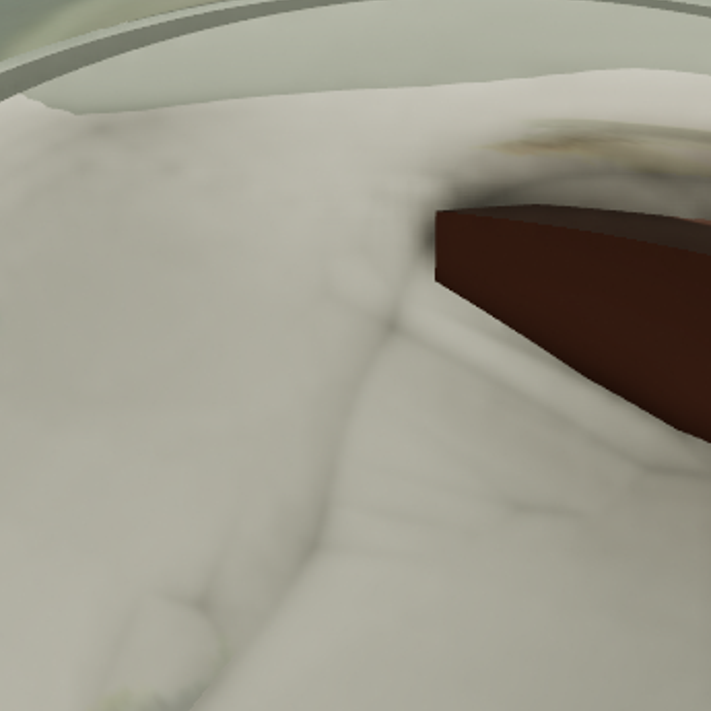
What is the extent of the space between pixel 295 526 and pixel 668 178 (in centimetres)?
13.9

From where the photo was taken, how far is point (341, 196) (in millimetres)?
160

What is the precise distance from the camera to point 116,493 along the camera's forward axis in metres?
0.108

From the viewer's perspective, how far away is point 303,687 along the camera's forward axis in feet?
0.334

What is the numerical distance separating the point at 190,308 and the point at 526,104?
0.085 metres

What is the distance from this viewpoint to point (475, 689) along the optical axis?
9.9 centimetres

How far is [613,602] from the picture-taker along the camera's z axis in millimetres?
113

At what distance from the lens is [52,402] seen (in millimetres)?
103

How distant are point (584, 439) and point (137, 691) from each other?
118 millimetres

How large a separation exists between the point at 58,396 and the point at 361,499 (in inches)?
2.73

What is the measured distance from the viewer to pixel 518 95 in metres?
0.132

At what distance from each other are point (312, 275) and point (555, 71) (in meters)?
0.076

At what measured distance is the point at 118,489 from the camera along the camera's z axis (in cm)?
10.9

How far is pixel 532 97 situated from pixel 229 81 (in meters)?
0.064

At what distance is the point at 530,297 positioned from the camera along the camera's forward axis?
0.527 feet

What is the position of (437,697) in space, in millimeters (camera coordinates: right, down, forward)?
(13, 57, 98)

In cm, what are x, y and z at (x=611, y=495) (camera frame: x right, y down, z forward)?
(6.0, 3.2, 14.2)

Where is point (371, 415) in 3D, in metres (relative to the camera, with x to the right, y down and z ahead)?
(0.004, 0.014, 0.155)
